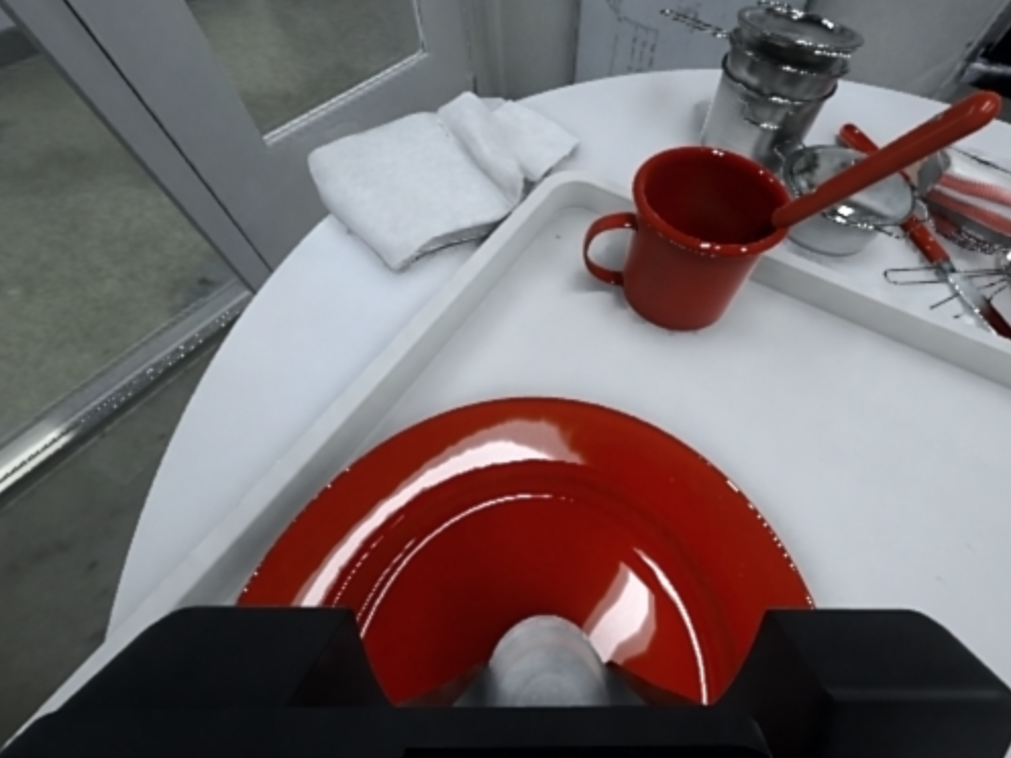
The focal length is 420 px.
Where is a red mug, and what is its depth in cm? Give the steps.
Pixel: (736, 192)
Opposite edges: (632, 183), (746, 279)
Span in pixels = sqrt((746 - 632)**2 + (279 - 183)**2) = 149 px
Real span ~ 8.6 cm
Distance = focal length * real span / span in pixels = 420 * 8.6 / 149 = 24.2 cm
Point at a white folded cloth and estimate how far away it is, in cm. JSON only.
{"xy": [404, 200], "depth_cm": 31.1}
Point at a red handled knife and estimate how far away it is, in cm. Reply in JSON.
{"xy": [979, 304], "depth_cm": 31.9}
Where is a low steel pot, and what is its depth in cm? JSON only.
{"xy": [824, 231], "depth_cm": 32.2}
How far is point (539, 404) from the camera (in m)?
0.227
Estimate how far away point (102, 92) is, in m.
0.727
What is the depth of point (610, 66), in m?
1.252
